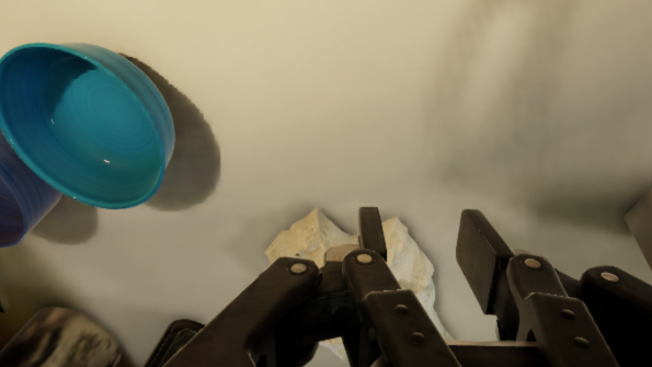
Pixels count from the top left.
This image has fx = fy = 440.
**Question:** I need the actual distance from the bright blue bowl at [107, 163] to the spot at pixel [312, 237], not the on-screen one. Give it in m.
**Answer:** 0.166 metres

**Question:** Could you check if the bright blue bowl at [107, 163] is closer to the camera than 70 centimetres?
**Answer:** Yes

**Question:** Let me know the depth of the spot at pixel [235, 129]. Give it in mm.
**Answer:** 305 millimetres

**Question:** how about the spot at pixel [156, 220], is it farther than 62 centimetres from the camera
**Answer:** No

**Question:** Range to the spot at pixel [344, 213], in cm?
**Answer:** 32.5 centimetres

